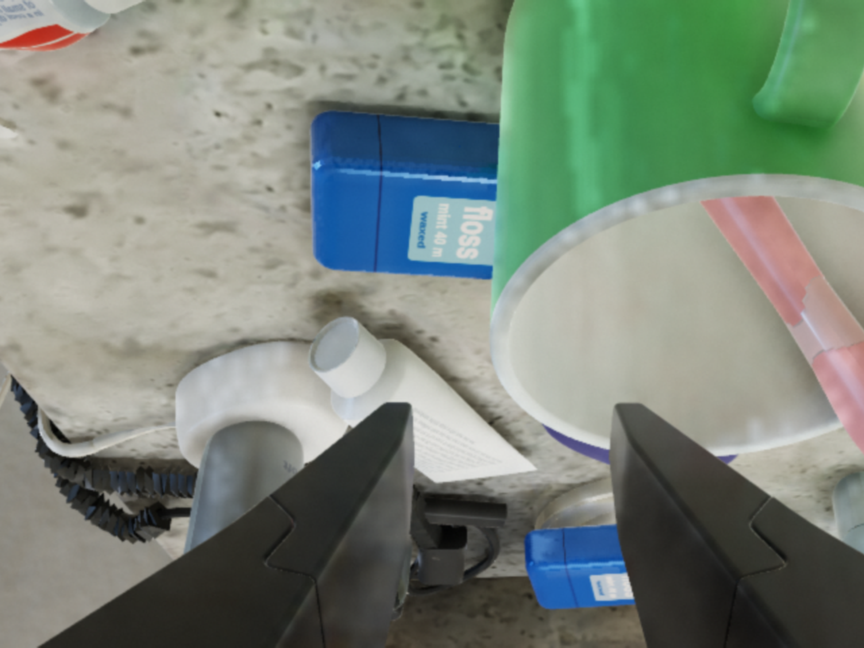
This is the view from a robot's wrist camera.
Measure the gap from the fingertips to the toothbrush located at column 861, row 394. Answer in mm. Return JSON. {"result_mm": 65}
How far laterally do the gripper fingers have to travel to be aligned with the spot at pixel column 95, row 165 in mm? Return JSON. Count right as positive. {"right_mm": -103}
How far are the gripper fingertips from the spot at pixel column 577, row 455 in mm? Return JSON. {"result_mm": 231}
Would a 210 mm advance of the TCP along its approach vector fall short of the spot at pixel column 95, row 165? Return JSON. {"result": false}
